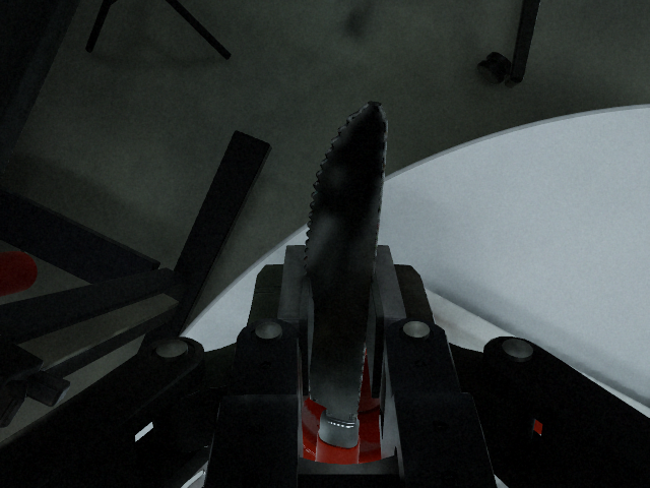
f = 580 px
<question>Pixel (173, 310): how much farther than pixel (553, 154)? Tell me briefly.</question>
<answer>24.4 in.</answer>
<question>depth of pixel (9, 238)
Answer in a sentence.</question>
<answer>That's 39.9 in.</answer>
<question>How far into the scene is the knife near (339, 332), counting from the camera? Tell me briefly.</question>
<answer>Around 5.9 in.</answer>
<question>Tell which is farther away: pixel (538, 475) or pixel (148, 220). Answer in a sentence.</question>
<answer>Pixel (148, 220) is further.</answer>
